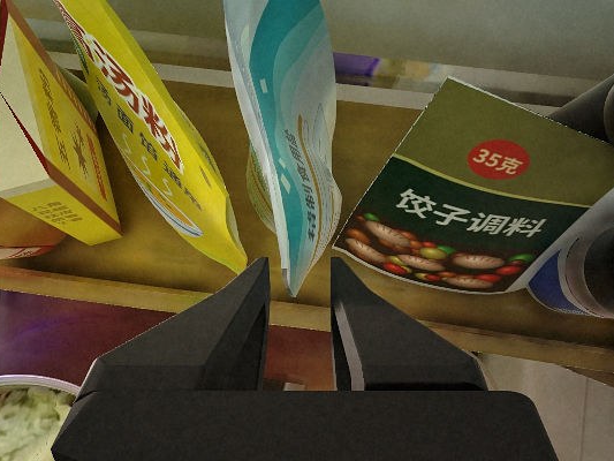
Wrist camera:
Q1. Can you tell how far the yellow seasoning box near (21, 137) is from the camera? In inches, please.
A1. 6.9 inches

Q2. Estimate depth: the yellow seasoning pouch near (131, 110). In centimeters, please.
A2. 18.8 centimeters

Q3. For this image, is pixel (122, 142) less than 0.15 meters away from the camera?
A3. nope

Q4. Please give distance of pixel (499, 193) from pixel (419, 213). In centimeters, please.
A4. 3.7 centimeters

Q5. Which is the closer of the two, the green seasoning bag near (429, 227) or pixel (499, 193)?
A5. pixel (499, 193)

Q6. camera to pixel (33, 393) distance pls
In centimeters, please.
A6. 51.1 centimeters

